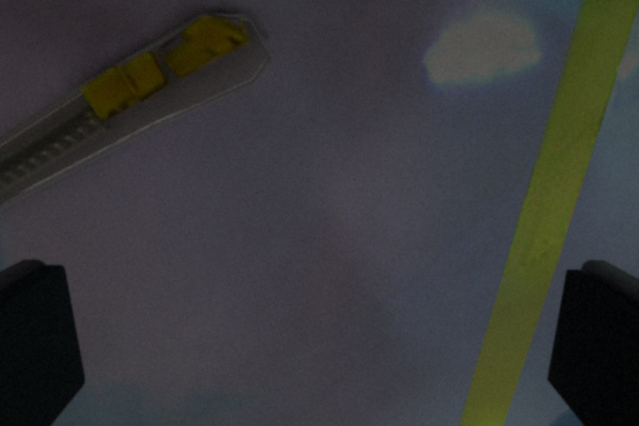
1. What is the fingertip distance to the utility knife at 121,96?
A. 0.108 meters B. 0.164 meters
A
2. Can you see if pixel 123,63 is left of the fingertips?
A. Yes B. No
A
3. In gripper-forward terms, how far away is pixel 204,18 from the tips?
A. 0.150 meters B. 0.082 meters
B
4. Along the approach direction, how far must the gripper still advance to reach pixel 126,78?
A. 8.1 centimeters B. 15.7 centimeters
A
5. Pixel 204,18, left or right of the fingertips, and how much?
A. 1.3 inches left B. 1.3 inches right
A
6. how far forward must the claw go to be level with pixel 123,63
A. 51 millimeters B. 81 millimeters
B
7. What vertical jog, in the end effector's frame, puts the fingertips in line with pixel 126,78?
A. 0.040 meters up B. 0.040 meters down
A
